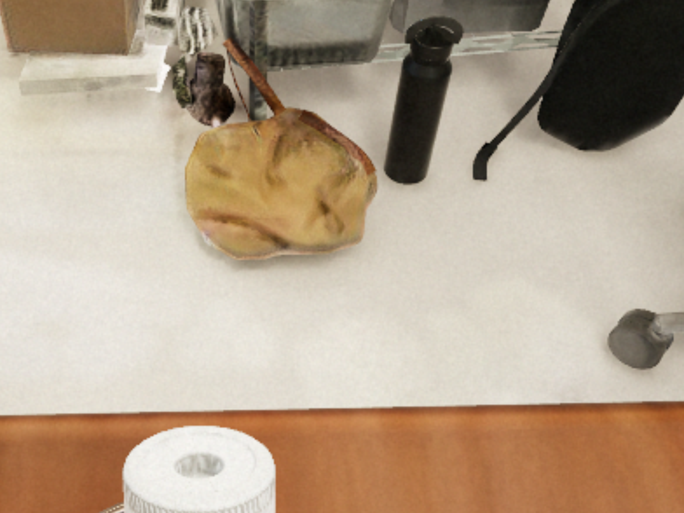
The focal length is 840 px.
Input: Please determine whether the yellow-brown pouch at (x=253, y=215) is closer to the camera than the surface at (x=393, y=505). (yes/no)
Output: no
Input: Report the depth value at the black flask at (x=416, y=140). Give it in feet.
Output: 5ft, roughly.
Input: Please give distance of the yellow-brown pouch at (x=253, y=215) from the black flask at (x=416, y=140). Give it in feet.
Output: approx 1ft
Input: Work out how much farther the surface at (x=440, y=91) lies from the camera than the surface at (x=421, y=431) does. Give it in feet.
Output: The surface at (x=440, y=91) sits 4ft further back.
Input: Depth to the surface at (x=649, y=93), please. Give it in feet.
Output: Maybe 5ft.
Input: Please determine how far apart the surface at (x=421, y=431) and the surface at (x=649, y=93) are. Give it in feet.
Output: They're about 4ft apart.
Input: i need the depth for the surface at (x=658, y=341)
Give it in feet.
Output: Looks like 4ft.
